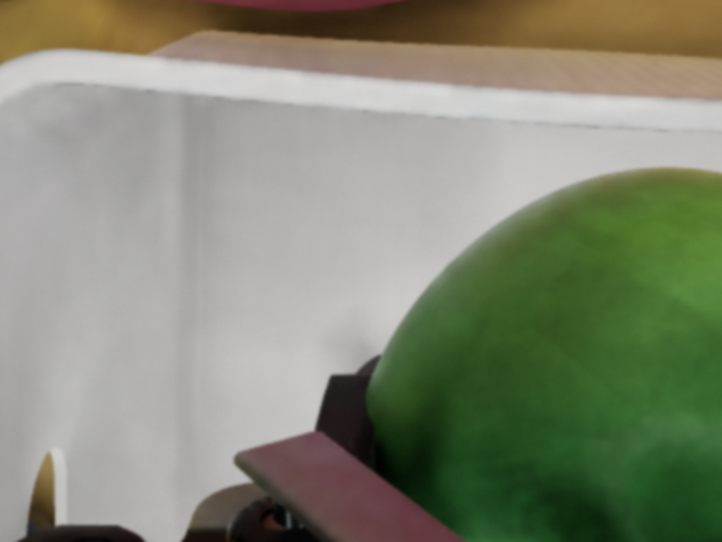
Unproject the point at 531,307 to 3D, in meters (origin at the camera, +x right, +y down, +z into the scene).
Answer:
(0.019, 0.004, 0.126)

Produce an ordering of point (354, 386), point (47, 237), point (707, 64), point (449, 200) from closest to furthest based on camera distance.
1. point (354, 386)
2. point (47, 237)
3. point (707, 64)
4. point (449, 200)

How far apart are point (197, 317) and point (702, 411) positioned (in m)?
0.278

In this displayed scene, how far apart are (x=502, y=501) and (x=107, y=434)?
0.685ft

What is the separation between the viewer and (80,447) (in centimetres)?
29.2

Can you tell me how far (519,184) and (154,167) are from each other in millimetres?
112

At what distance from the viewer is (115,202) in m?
0.296

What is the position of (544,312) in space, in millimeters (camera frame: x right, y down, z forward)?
(20, 5, 125)

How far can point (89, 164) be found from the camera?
271 mm

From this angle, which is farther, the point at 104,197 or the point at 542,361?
the point at 104,197

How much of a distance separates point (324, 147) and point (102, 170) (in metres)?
0.095

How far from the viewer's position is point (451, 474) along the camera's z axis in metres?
0.129

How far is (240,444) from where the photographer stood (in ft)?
1.284

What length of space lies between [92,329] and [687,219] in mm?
192

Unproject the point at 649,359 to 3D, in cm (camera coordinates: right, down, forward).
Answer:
(3.0, 0.9, 11.7)

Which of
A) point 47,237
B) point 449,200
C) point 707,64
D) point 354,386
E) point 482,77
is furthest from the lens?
point 449,200

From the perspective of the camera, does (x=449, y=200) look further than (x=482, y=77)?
Yes

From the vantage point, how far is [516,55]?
1.045 ft

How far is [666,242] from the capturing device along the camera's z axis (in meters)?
0.126

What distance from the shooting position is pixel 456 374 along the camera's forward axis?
12.9 centimetres

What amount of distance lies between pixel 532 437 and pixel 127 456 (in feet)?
0.764

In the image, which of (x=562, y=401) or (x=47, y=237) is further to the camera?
(x=47, y=237)

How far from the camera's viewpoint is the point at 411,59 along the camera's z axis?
30.3 centimetres
